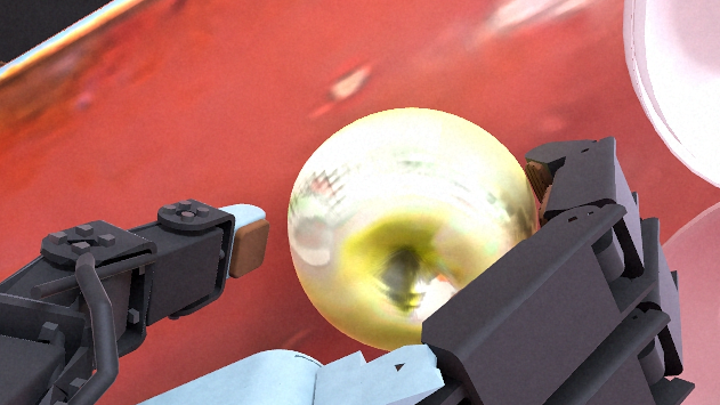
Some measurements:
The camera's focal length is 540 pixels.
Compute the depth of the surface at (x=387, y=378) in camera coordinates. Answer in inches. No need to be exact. 4 inches
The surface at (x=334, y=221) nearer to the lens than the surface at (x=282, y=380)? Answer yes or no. No
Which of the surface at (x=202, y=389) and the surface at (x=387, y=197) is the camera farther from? The surface at (x=387, y=197)
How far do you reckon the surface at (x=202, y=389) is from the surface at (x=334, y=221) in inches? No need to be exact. 3 inches
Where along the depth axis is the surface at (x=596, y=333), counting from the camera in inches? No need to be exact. 4 inches
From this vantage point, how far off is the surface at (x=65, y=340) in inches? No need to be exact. 4 inches
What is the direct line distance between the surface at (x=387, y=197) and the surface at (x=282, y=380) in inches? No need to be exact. 3 inches
